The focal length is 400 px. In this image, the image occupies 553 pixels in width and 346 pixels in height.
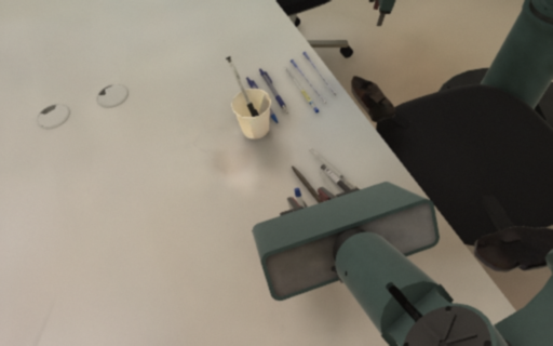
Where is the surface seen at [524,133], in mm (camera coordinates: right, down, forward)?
(648, -103, 1033)

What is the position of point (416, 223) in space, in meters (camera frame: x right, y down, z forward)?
(0.119, 0.043, 0.337)

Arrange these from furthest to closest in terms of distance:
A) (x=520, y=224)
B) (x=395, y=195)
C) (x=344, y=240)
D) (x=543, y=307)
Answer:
(x=520, y=224) > (x=395, y=195) > (x=344, y=240) > (x=543, y=307)

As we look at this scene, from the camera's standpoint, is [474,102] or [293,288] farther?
[474,102]

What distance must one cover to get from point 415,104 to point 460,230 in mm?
388

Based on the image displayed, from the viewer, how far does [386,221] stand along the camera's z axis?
332mm

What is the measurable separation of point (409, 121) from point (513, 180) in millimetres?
289

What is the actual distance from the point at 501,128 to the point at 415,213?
2.861 ft

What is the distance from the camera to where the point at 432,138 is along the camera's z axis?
1.043 metres

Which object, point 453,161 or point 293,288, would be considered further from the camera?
point 453,161

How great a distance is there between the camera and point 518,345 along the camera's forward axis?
0.210m

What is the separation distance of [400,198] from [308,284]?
111 millimetres

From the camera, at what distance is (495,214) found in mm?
871

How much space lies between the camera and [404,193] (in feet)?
1.179

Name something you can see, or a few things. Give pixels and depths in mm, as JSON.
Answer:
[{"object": "oval disc", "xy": [61, 114], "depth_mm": 804}, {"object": "dark brown click pen", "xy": [317, 197], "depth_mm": 653}, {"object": "white paper cup", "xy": [248, 123], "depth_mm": 695}]

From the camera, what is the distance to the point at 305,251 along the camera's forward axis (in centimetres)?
32.4

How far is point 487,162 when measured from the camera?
3.256 ft

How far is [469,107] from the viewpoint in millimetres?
1093
